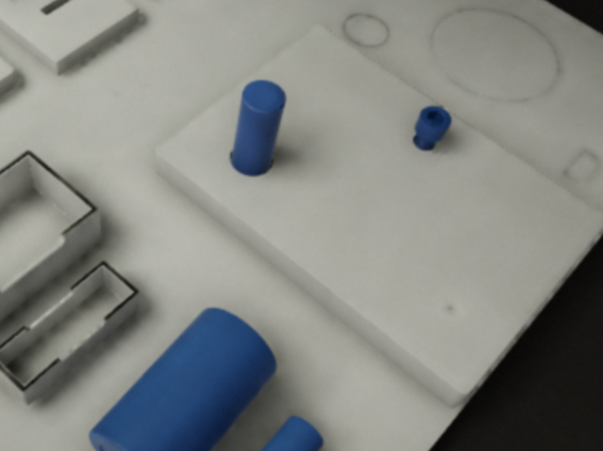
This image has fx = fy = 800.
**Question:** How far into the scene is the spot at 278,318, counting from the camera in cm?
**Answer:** about 29.8 cm

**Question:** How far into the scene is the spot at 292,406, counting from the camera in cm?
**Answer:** about 28.0 cm

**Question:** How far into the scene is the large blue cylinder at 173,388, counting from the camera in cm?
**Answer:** about 24.1 cm

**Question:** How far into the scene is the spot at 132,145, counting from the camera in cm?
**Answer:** about 33.2 cm

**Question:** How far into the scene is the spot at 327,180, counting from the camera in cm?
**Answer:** about 32.2 cm

